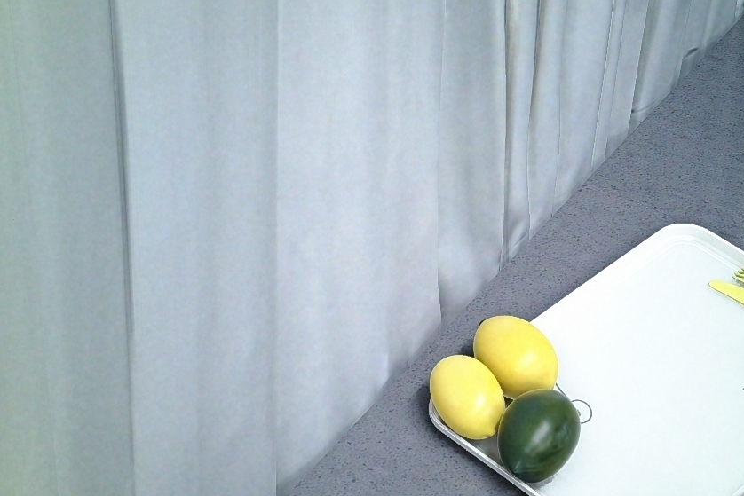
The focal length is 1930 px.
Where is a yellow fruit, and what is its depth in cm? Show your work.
Pixel: (466, 389)
Endpoints: (447, 356), (487, 437)
Size in the image = √((487 - 447)² + (437 - 356)²) = 90 px
True size ≈ 7.8 cm
Distance from the camera = focal length × true size / size in the image = 1930 × 7.8 / 90 = 167.3 cm
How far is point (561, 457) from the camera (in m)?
1.559
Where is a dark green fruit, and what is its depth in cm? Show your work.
Pixel: (527, 454)
Endpoints: (508, 472), (565, 396)
Size in the image = √((565 - 508)² + (472 - 396)²) = 95 px
True size ≈ 8.0 cm
Distance from the camera = focal length × true size / size in the image = 1930 × 8.0 / 95 = 162.5 cm
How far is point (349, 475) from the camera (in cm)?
158.2
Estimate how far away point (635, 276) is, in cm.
178.5
